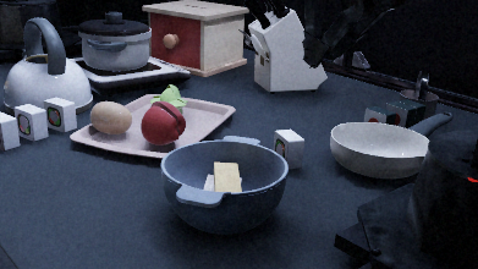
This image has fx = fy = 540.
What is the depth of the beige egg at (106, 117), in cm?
66.9
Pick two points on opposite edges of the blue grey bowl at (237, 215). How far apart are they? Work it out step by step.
Real span: about 11.6 cm
Opposite edges: (166, 198), (287, 173)
Span in the image = sqrt((287 - 166)^2 + (198 - 173)^2) = 124 px
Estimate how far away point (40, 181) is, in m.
0.565
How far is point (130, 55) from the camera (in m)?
0.838
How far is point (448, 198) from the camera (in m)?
0.394
